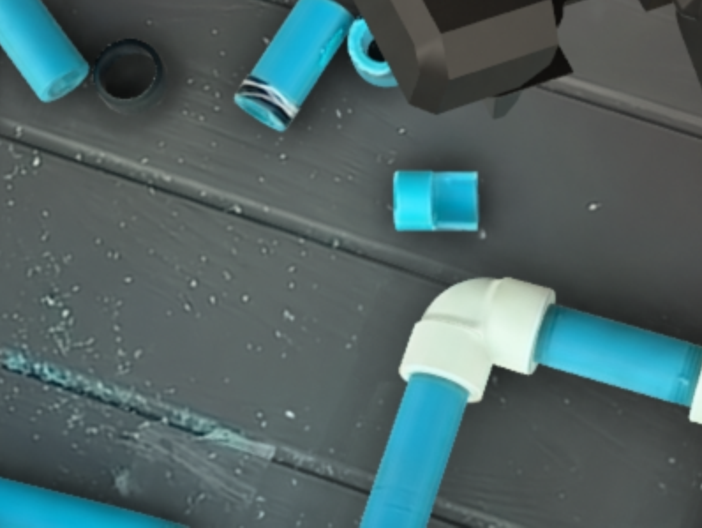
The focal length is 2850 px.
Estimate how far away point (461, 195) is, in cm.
101.4
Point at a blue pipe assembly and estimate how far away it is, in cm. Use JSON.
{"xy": [471, 313], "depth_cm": 97.4}
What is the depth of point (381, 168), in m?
1.024
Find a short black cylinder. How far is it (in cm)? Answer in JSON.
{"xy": [143, 106], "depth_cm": 103.1}
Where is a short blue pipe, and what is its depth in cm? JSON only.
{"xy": [30, 45], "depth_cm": 102.4}
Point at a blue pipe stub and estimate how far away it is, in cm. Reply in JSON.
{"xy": [258, 94], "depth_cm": 101.1}
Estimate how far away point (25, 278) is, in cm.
102.4
